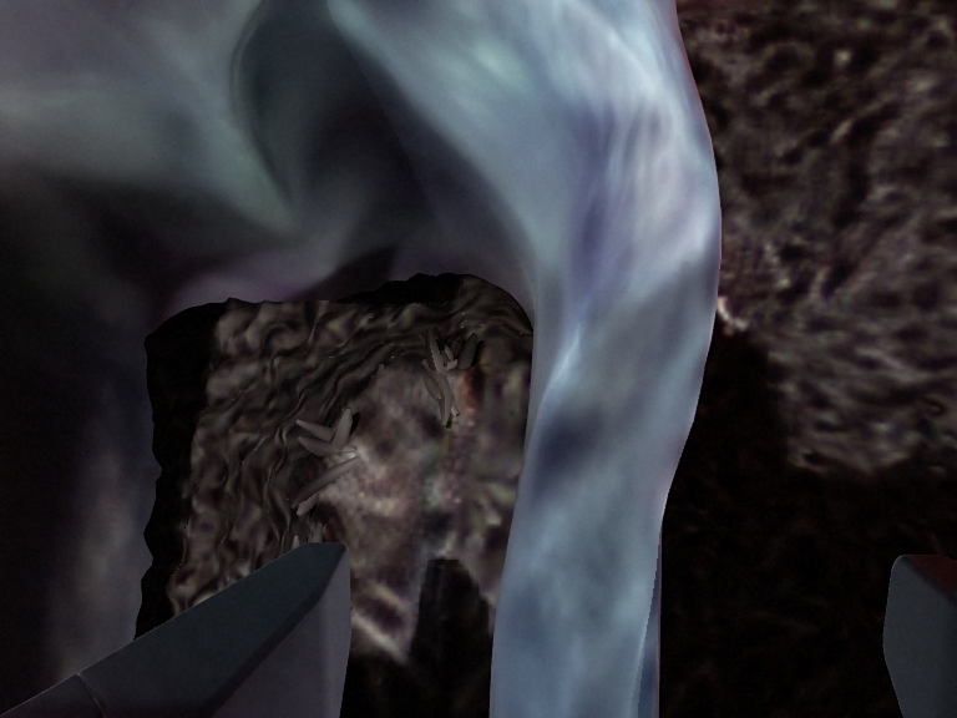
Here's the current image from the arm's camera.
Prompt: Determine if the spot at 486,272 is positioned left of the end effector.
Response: Yes.

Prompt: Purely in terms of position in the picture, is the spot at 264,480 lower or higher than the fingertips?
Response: Higher.

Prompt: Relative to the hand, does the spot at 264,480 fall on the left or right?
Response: Left.

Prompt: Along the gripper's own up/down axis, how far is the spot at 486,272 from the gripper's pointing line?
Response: 1.6 cm up.

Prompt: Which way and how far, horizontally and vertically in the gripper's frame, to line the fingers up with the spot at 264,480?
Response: 4.6 cm to the left and 1.3 cm down.

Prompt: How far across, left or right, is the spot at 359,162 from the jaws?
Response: 2.9 cm to the left.

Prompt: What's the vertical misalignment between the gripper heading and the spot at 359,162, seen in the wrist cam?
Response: 3.5 cm up.

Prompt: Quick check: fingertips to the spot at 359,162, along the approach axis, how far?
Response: About 4.6 cm.

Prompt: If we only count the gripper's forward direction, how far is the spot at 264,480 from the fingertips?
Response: About 5.9 cm.

